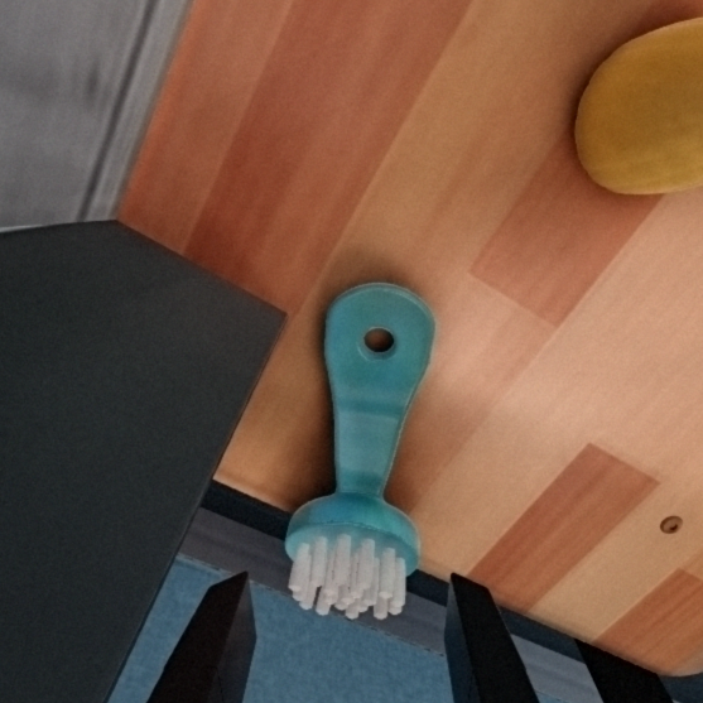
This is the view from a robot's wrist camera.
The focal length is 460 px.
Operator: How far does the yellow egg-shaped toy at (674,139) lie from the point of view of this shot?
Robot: 81 millimeters
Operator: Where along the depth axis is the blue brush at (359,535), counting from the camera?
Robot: 121 millimeters
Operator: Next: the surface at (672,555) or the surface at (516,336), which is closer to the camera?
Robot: The surface at (516,336)
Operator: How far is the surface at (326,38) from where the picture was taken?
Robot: 101 millimeters
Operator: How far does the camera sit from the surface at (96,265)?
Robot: 84 millimeters
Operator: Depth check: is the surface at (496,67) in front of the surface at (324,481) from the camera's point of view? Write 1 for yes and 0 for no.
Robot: 1
